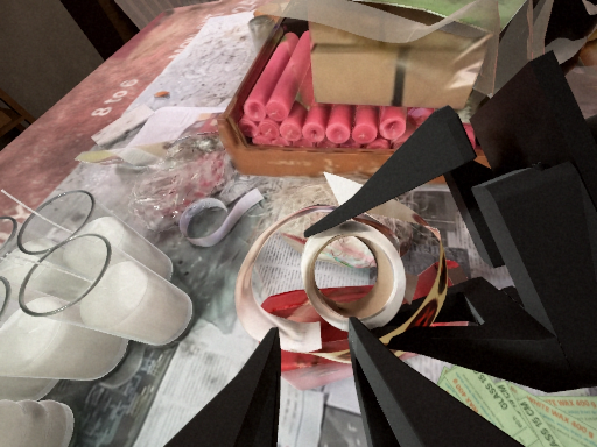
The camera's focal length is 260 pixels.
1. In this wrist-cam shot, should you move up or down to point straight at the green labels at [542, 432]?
down
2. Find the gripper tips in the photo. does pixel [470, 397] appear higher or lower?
lower
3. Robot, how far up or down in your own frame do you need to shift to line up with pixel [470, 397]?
down 165 millimetres
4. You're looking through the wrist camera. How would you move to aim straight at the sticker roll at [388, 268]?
right 42 millimetres; up 8 millimetres
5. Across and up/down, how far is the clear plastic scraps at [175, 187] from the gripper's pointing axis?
left 215 millimetres; down 27 millimetres
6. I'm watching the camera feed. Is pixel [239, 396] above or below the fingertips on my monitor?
below
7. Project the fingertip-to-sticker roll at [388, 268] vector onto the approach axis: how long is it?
around 38 millimetres
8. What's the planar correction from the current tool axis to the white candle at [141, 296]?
left 165 millimetres; down 85 millimetres
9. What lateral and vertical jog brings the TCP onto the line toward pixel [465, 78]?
right 189 millimetres; up 126 millimetres
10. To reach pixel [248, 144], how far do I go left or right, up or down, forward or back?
left 87 millimetres; up 43 millimetres; forward 365 millimetres
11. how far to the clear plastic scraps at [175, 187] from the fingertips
around 416 millimetres
